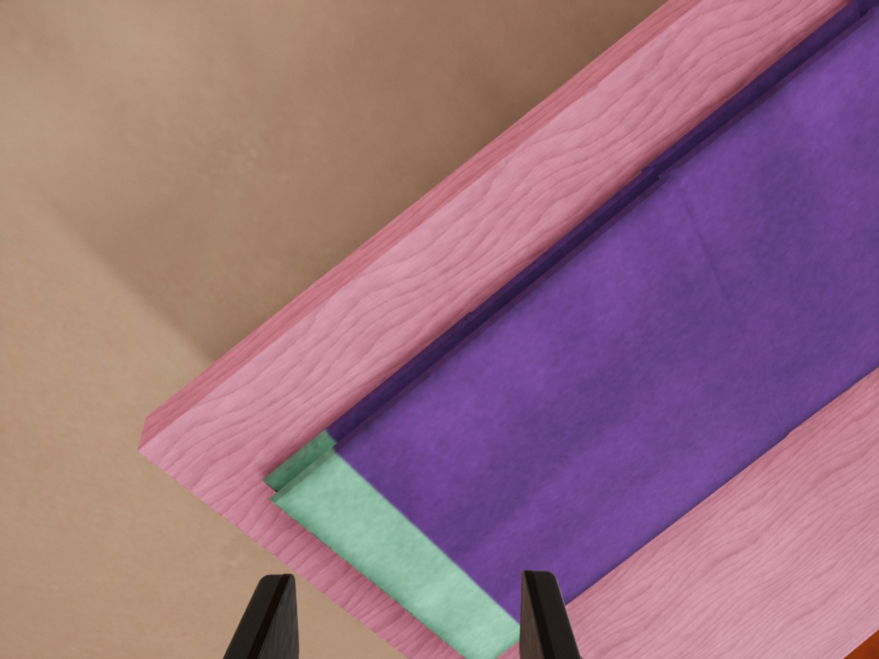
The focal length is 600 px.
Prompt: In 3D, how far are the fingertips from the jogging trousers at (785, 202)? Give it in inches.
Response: 6.9 inches

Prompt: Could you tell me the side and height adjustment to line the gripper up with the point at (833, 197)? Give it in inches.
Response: right by 5.6 inches, up by 3.2 inches

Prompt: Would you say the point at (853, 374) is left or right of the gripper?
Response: right

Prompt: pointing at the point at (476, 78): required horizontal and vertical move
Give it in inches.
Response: right by 0.8 inches, up by 5.0 inches

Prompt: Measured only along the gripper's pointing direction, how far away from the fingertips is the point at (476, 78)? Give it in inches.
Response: 5.8 inches

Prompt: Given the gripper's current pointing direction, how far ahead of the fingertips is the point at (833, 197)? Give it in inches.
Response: 4.0 inches

